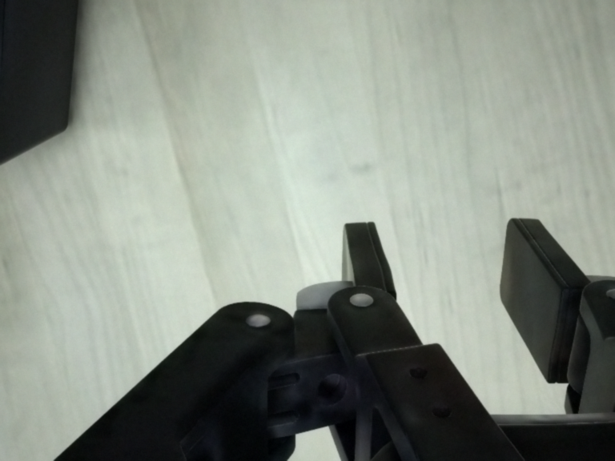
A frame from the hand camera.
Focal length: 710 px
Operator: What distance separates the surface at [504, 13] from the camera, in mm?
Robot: The surface at [504, 13] appears at a camera distance of 257 mm.
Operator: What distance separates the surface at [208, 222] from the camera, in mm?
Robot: The surface at [208, 222] appears at a camera distance of 304 mm.
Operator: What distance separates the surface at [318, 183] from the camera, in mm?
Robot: The surface at [318, 183] appears at a camera distance of 289 mm.
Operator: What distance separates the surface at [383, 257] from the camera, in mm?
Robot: The surface at [383, 257] appears at a camera distance of 150 mm.
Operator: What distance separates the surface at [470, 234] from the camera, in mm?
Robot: The surface at [470, 234] appears at a camera distance of 278 mm.
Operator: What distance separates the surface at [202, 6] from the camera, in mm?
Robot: The surface at [202, 6] appears at a camera distance of 283 mm.
